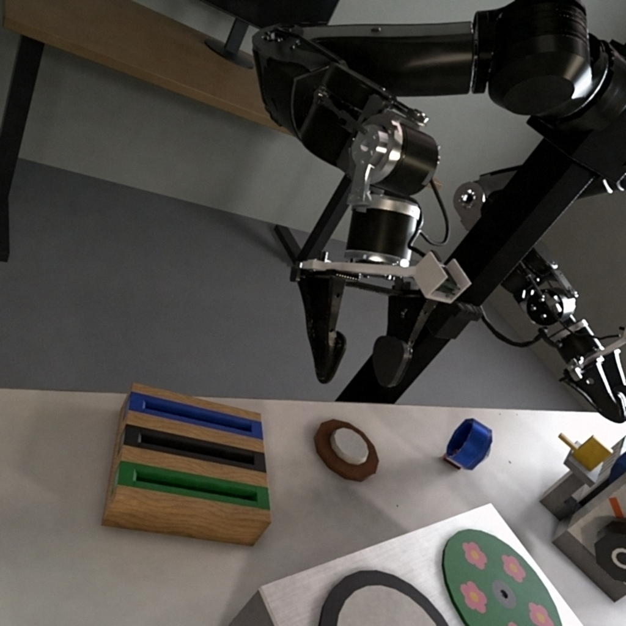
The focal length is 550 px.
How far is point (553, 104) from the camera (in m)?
0.58
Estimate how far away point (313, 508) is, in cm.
57.4
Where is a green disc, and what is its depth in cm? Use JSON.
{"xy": [474, 571], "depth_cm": 47.4}
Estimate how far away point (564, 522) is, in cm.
74.8
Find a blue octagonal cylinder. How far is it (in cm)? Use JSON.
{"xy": [468, 440], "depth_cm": 70.2}
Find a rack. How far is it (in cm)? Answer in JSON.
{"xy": [203, 443], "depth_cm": 51.6}
